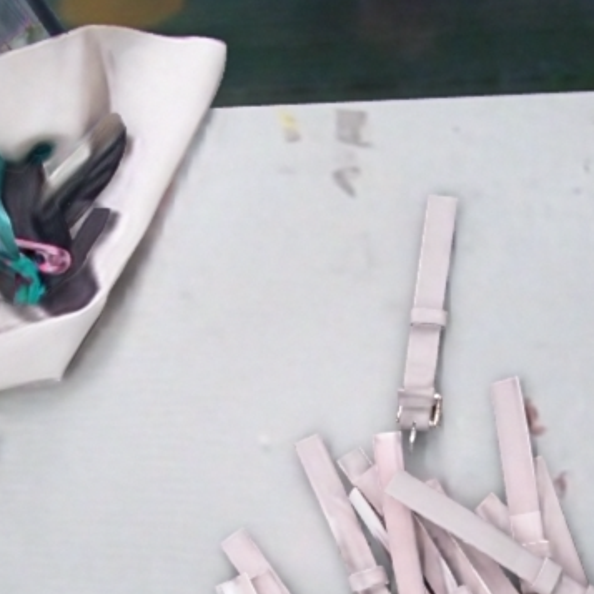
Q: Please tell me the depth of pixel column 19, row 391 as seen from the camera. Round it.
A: 79 centimetres
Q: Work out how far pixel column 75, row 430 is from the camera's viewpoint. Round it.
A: 78 centimetres
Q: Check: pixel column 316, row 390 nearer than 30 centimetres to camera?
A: no
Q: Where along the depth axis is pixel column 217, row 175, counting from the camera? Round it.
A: 81 centimetres
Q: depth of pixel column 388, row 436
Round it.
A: 69 centimetres
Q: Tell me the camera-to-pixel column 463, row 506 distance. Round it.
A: 67 centimetres
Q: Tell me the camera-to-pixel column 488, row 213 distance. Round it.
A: 75 centimetres
